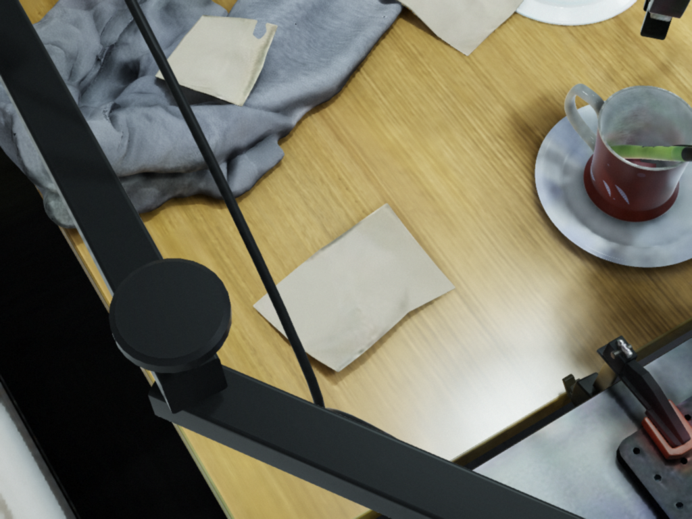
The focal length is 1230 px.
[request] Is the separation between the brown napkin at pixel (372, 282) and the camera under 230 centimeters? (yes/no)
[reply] yes
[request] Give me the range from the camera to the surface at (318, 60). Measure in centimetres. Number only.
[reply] 121.2
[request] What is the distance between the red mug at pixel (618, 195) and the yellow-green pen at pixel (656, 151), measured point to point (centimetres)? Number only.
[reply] 5.7
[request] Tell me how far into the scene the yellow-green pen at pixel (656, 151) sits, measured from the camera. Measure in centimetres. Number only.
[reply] 109.4
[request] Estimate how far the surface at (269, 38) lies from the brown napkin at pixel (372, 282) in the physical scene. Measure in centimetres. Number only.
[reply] 26.5
